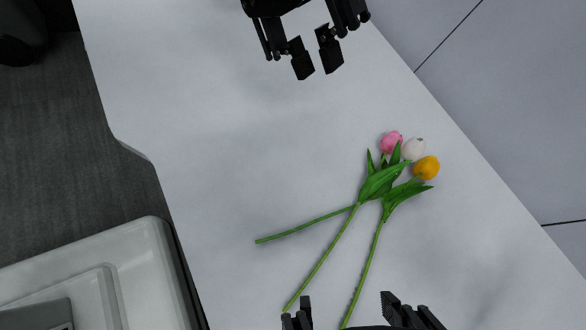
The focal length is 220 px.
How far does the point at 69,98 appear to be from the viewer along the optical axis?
3.383ft

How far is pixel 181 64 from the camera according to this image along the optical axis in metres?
0.363

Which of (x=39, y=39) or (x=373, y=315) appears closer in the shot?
(x=373, y=315)

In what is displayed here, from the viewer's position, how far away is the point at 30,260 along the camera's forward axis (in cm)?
54.6

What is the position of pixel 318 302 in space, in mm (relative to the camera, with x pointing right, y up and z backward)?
(32, -170, -266)

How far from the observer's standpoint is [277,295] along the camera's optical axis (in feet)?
0.850

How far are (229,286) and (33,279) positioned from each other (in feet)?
2.099

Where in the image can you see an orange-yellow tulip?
(420, 169)

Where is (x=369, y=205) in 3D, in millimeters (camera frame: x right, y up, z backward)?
(121, -63, -340)

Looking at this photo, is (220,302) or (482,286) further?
(482,286)

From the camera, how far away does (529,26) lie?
34.4 centimetres

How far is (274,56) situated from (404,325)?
0.760 feet

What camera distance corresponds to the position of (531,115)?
380 millimetres

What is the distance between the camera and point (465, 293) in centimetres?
31.8

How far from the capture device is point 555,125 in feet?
1.183

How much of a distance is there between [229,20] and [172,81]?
0.636 feet

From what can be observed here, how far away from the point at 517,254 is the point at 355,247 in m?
0.307

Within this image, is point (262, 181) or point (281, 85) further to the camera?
point (281, 85)
